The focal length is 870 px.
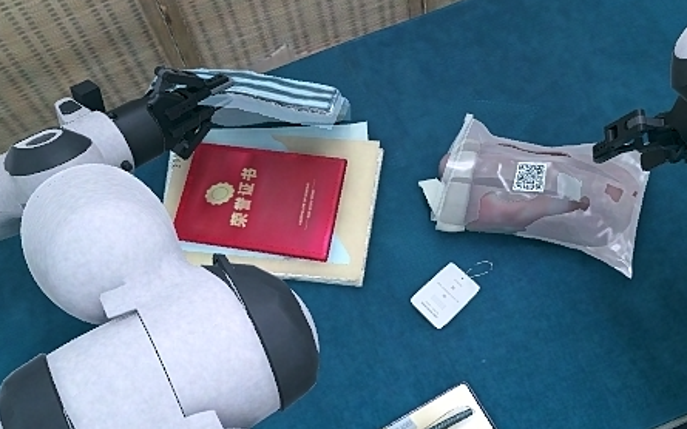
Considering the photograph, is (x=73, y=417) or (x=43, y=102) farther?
(x=43, y=102)

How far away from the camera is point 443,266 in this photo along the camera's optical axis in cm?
117.2

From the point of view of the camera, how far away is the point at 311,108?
1.10 m

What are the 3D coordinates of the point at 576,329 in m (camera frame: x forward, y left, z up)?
(1.110, -0.301, -0.149)

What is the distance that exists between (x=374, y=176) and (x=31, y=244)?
65.5 centimetres

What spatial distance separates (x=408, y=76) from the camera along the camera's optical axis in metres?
1.32

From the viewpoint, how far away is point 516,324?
3.683ft

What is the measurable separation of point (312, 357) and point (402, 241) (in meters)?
0.61

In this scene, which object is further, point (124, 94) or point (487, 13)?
point (124, 94)

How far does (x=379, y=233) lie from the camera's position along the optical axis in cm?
120.5

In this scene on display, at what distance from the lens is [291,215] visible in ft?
3.97

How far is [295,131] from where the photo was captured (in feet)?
4.20

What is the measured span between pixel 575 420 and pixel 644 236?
0.893ft

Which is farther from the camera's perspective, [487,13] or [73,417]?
[487,13]

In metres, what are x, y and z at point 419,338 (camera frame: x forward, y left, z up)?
(1.131, -0.099, -0.162)

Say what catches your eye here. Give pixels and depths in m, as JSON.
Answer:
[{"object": "translucent plastic bag", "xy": [571, 181], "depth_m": 1.109}, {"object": "cream spiral notebook", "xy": [369, 153], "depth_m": 1.245}, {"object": "red certificate book", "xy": [250, 209], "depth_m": 1.222}]

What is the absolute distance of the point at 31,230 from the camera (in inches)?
25.22

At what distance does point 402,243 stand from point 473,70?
0.30m
